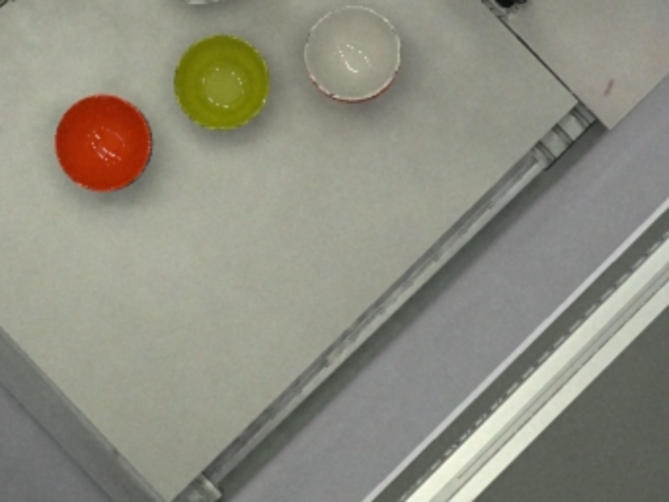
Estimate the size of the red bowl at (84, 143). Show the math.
Actual span: about 11.3 cm
Edges: (68, 177), (136, 109)
Apparent span = sqrt((136 - 68)^2 + (177 - 109)^2) = 96 px
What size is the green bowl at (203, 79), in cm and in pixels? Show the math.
Actual span: about 11.4 cm
Edges: (173, 83), (269, 83)
Apparent span = 269 - 173 = 96 px
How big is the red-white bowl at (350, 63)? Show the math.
Actual span: about 11.4 cm
Edges: (318, 87), (386, 19)
Apparent span = sqrt((386 - 318)^2 + (87 - 19)^2) = 96 px
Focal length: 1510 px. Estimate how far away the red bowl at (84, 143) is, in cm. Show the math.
Distance from the camera = focal length * actual span / apparent span = 1510 * 11.3 / 96 = 177.7 cm
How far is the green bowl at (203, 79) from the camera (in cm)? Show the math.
Distance from the camera = focal length * actual span / apparent span = 1510 * 11.4 / 96 = 179.3 cm
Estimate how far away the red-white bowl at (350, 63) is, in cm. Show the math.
Distance from the camera = focal length * actual span / apparent span = 1510 * 11.4 / 96 = 179.3 cm
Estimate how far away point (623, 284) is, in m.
0.945
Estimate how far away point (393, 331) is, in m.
1.872
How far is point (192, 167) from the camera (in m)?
1.832
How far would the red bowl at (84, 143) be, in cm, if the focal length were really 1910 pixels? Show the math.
Distance from the camera = focal length * actual span / apparent span = 1910 * 11.3 / 96 = 224.8 cm
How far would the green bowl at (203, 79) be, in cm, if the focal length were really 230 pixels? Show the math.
Distance from the camera = focal length * actual span / apparent span = 230 * 11.4 / 96 = 27.3 cm
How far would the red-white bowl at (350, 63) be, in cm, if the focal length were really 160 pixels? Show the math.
Distance from the camera = focal length * actual span / apparent span = 160 * 11.4 / 96 = 19.0 cm
